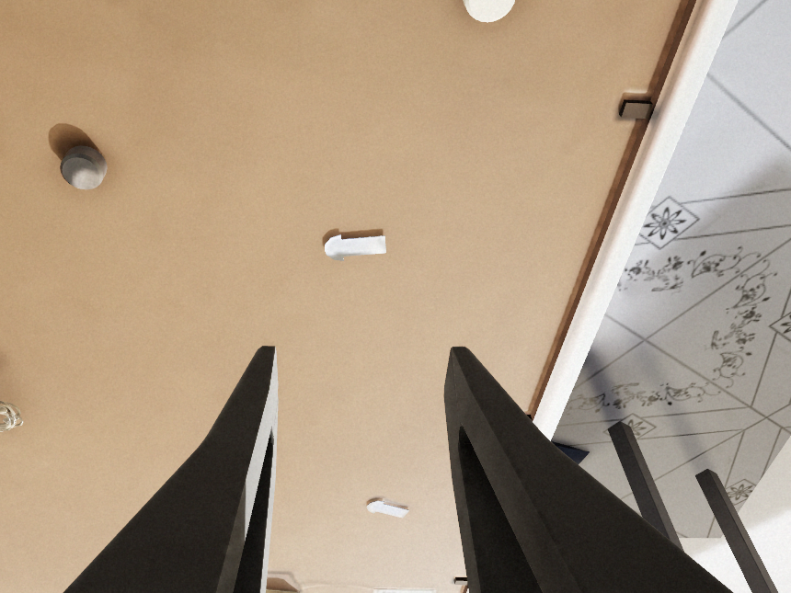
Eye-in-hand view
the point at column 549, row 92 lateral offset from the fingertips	right: 51 millimetres
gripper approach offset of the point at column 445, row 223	70 millimetres
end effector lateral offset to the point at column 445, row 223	right: 29 millimetres
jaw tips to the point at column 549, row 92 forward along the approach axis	70 millimetres
